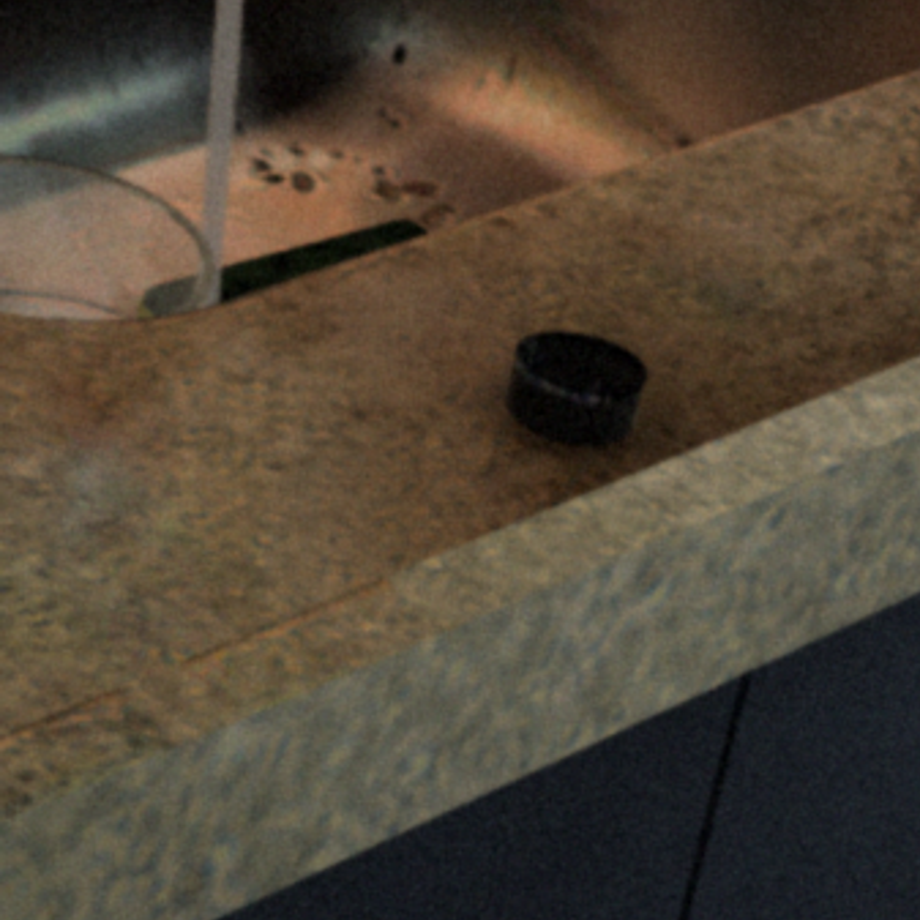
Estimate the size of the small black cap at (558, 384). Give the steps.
Physical size ≈ 2.9 cm
Endpoints: (511, 373), (638, 405)
Size in pixels = sqrt((638 - 511)^2 + (405 - 373)^2) = 131 px
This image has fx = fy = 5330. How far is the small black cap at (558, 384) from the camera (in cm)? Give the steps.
Distance from the camera = focal length * physical size / size in pixels = 5330 * 2.9 / 131 = 118.0 cm
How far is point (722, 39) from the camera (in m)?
1.573
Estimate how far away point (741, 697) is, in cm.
126.6
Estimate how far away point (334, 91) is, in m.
1.635
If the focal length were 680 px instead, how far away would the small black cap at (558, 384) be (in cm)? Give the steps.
Distance from the camera = focal length * physical size / size in pixels = 680 * 2.9 / 131 = 15.1 cm
